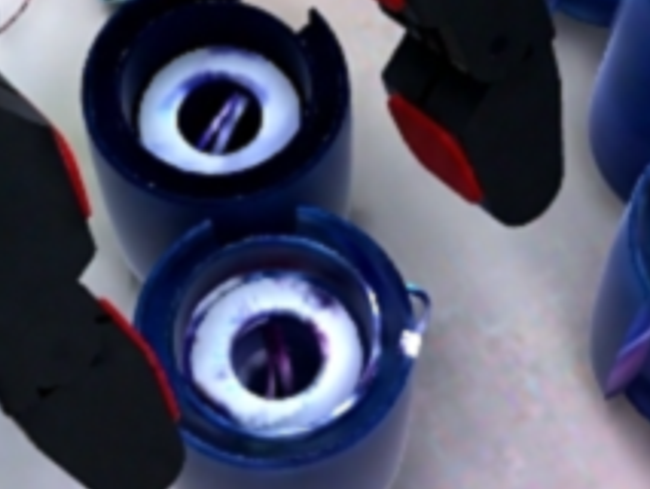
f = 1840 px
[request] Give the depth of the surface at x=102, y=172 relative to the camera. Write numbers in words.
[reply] sixty-two centimetres
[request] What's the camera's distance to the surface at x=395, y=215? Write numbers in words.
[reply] seventy-two centimetres
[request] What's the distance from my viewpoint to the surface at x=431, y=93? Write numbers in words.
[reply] fifty centimetres
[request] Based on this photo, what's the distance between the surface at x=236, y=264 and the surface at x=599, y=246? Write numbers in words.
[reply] seventeen centimetres
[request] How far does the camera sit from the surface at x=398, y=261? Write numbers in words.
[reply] seventy-one centimetres
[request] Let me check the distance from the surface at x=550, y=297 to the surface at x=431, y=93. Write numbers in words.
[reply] twenty-two centimetres
